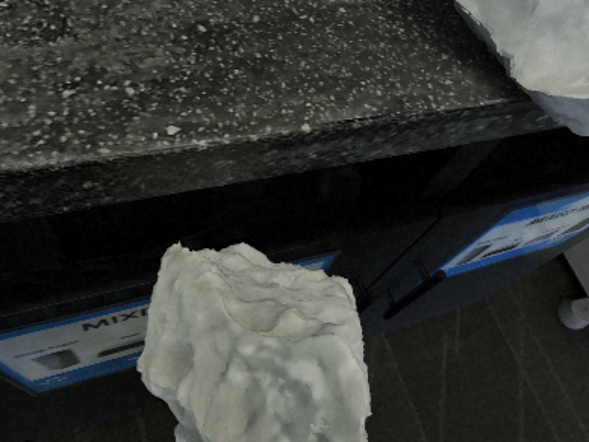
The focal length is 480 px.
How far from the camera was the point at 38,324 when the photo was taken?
33.6 cm

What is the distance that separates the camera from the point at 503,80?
0.834 ft

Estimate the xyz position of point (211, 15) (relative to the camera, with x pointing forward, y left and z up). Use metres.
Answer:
(0.228, 0.039, 0.095)

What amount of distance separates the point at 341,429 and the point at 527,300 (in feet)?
4.107

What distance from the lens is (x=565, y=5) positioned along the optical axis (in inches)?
8.43

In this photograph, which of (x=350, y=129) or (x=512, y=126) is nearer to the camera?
(x=350, y=129)

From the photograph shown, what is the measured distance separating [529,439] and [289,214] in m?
0.971

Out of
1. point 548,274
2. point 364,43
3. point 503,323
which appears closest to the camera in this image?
point 364,43

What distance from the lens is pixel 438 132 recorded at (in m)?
0.250

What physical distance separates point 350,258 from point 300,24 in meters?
0.256

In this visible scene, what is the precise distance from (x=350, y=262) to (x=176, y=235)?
697 millimetres

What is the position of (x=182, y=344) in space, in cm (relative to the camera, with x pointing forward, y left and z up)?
(19.8, 4.6, -5.1)

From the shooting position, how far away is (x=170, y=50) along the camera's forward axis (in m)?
0.213

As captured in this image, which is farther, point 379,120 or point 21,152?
point 379,120

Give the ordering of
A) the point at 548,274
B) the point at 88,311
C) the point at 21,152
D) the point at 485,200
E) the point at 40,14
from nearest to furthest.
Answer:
the point at 21,152 < the point at 40,14 < the point at 88,311 < the point at 485,200 < the point at 548,274

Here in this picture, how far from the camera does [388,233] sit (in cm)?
42.6

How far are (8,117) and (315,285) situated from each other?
5.46 inches

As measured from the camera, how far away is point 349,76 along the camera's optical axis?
0.230 metres

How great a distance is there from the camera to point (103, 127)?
0.188 metres

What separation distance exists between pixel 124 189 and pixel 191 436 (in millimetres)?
106

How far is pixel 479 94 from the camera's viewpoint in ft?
0.804

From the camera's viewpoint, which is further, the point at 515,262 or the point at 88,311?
the point at 515,262

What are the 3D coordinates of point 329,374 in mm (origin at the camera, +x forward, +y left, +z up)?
(150, -11, -48)
